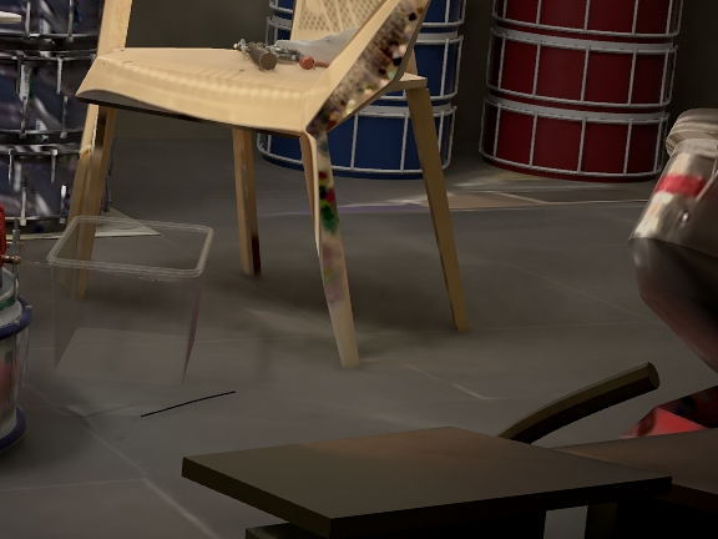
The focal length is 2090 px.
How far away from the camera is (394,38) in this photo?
3047mm

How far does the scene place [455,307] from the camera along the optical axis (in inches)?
132.13

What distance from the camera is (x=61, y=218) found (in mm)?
3826

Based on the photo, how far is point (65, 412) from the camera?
106.57 inches

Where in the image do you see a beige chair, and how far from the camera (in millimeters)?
(242, 89), 3125 millimeters

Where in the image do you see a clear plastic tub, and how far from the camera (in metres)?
[97, 313], 2.844 metres

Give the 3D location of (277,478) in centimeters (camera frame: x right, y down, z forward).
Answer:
(-7.8, 20.0, 200.3)

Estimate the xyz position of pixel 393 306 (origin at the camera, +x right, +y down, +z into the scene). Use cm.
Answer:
(5.7, 6.2, 350.3)

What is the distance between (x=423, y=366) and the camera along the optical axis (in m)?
3.12

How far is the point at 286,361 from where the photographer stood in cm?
307.3

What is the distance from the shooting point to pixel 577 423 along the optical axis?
2877 mm

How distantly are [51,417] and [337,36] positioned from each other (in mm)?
946

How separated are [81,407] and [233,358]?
1.226 feet

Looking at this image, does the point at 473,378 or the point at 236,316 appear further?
the point at 236,316

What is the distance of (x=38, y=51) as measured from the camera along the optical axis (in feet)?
12.29

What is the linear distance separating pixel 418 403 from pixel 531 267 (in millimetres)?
1078

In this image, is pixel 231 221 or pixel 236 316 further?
pixel 231 221

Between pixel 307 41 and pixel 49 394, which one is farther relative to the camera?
pixel 307 41

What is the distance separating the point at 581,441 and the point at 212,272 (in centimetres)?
103.6
